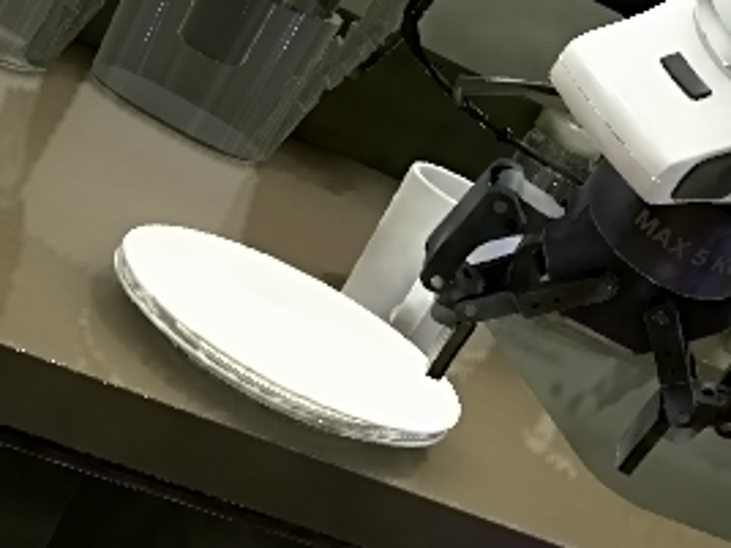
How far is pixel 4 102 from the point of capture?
3.982 feet

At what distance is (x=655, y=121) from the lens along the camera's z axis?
2.091 ft

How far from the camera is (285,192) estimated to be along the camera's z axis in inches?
53.77

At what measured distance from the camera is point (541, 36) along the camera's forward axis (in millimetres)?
1578

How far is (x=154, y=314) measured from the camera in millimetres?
941

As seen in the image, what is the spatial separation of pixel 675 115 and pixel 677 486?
1.011 metres

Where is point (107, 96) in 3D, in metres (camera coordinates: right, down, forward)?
(-0.184, -0.126, 1.354)

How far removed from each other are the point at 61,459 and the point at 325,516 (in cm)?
13.6

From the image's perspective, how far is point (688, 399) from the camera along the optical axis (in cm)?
77.6

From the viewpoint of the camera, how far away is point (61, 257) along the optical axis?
1.010 metres

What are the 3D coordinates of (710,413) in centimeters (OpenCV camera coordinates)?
(14.3, 5.8, 78.4)

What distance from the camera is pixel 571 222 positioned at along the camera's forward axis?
28.97 inches

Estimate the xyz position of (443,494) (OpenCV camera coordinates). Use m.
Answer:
(0.040, 0.115, 0.980)

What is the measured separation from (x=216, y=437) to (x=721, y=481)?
0.802 m

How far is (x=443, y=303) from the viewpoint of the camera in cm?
77.5
